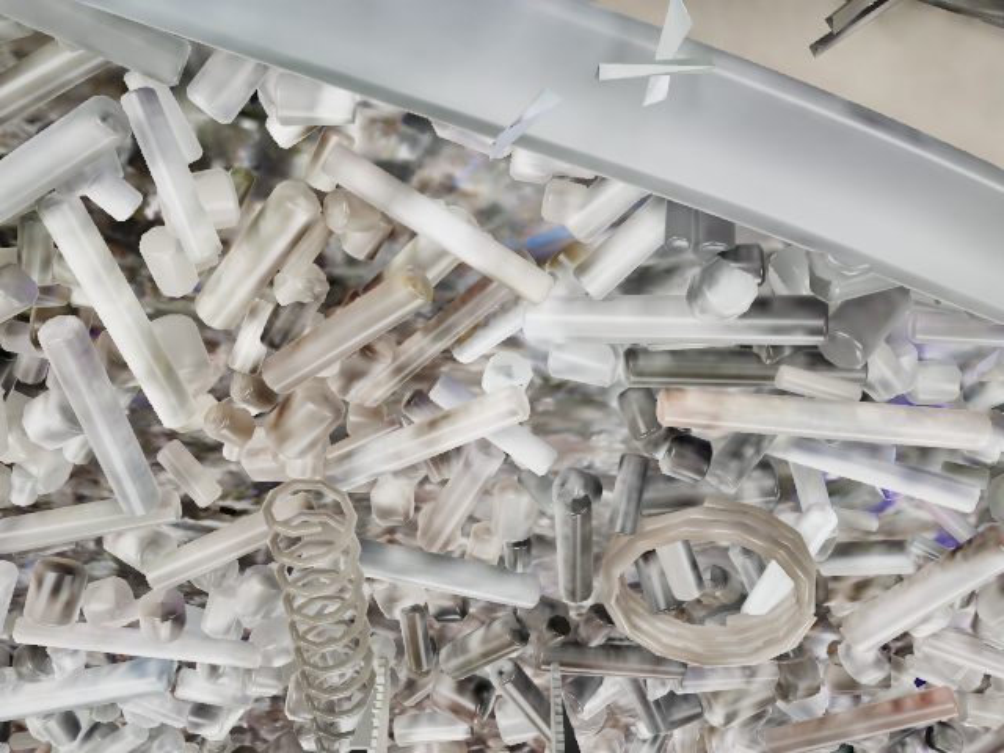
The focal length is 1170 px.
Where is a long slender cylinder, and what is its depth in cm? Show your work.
Pixel: (717, 413)
Opposite edges: (657, 405), (991, 432)
Size in pixels = √((991 − 657)² + (432 − 405)²) = 335 px
Physical size ≈ 3.6 cm
Depth = focal length × physical size / size in pixels = 1170 × 3.6 / 335 = 12.6 cm
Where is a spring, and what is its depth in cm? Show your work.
Pixel: (306, 643)
Opposite edges: (288, 621), (368, 604)
Size in pixels = √((368 − 288)² + (621 − 604)²) = 82 px
Physical size ≈ 1.0 cm
Depth = focal length × physical size / size in pixels = 1170 × 1.0 / 82 = 14.3 cm
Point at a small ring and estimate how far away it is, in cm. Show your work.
Pixel: (725, 521)
Opposite edges: (601, 582), (815, 582)
Size in pixels = 815 − 601 = 214 px
Physical size ≈ 2.5 cm
Depth = focal length × physical size / size in pixels = 1170 × 2.5 / 214 = 13.7 cm
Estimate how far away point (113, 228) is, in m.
0.127
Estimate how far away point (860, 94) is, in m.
0.133
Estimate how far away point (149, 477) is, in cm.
13.1
